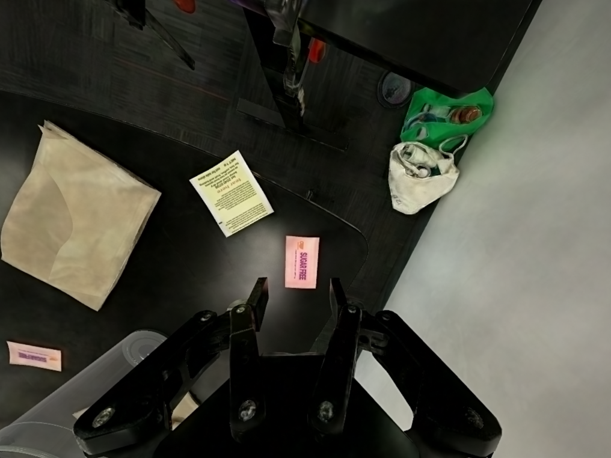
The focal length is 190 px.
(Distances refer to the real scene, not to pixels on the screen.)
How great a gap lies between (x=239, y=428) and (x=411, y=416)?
3.775 feet

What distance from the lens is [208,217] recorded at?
0.197 meters

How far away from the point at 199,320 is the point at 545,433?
33.12 inches

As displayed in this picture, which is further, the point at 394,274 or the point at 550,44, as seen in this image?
the point at 394,274

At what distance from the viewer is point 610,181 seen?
1.550 feet

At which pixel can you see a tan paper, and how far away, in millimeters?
(30, 240), 196 millimeters

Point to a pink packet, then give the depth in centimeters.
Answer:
[298, 249], 20.3 centimeters

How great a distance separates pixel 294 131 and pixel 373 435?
1.115 meters

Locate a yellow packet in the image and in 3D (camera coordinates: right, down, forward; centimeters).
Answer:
(238, 193), at (-6.5, -3.5, 18.7)

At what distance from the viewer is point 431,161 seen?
3.260 ft

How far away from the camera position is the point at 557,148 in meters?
0.600

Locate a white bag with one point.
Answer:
(430, 168)

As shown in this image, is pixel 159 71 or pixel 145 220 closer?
pixel 145 220

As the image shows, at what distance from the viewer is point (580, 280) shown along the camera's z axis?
47.0 cm

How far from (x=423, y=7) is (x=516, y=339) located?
0.826 meters

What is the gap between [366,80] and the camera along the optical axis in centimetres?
100.5

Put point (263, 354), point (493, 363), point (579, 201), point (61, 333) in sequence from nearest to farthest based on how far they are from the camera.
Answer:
point (263, 354) → point (61, 333) → point (579, 201) → point (493, 363)

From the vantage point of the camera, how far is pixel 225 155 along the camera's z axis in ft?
3.651

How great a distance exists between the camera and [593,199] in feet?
1.610

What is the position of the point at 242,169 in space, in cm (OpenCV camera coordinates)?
(-6.0, -5.7, 18.1)

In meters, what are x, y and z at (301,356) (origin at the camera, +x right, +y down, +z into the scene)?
(-0.002, 0.058, 0.088)
